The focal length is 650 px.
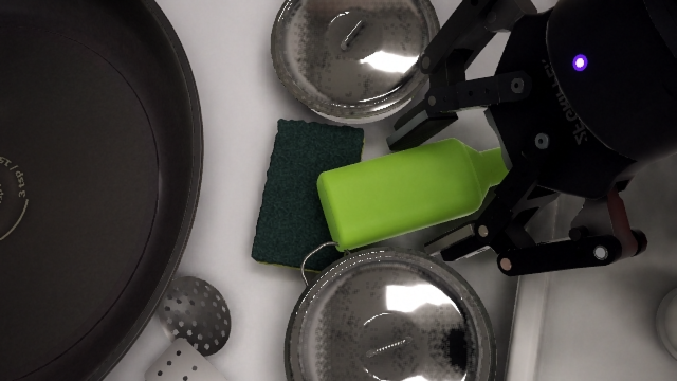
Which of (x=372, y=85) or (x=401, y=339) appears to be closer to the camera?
(x=401, y=339)

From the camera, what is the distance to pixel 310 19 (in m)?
0.383

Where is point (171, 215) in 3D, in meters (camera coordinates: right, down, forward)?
(-0.096, 0.014, 0.377)

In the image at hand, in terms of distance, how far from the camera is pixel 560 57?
23.6 cm

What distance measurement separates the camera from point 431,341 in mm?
314

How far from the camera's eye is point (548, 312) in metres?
0.347

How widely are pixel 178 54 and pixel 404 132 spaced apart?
0.128 m

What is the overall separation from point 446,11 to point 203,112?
0.538 feet

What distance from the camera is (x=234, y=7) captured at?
0.422 meters

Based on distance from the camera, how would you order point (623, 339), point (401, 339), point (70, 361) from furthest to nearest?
point (70, 361) → point (623, 339) → point (401, 339)

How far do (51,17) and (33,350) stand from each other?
211 mm

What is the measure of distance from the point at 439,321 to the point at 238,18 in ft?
0.758

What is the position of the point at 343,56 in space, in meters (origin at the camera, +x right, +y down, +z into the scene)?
(0.003, -0.076, 0.373)

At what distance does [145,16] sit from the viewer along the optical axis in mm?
376

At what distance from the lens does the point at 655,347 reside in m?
0.338

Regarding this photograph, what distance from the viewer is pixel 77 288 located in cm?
37.3

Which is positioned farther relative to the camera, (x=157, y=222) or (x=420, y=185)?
(x=157, y=222)
